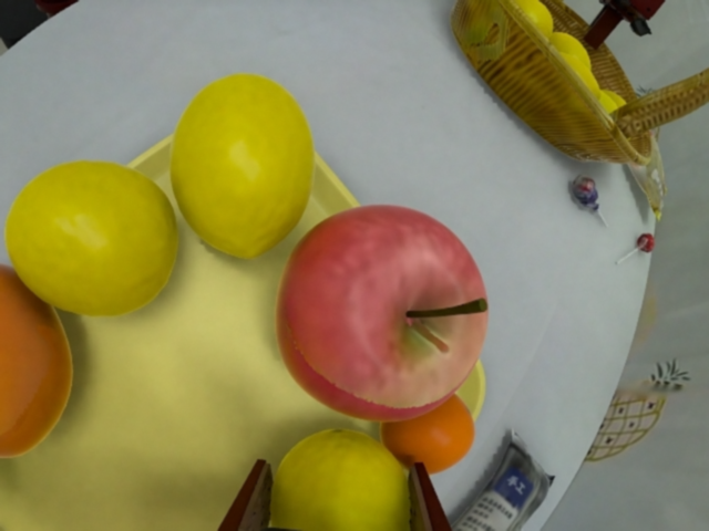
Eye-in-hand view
Input: For this image, determine the depth of the yellow lemon at pixel (113,258). Report lengths in inches.
Output: Estimated at 3.1 inches.
Input: The red apple at pixel (410,289) and the purple lollipop at pixel (581,193): which one is nearer to the camera?
Output: Going with the red apple.
Input: Estimate the true distance between the yellow lemon at pixel (113,258) and the red apple at pixel (410,289). Report lengths in inches.
Output: roughly 3.7 inches
Input: Say how far the purple lollipop at pixel (581,193) is from pixel (245,446). Report lengths in inches.
Output: That's roughly 12.6 inches.
Input: How far into the scene is pixel (245,446), counting from the camera in inches?
Output: The depth is 5.1 inches.
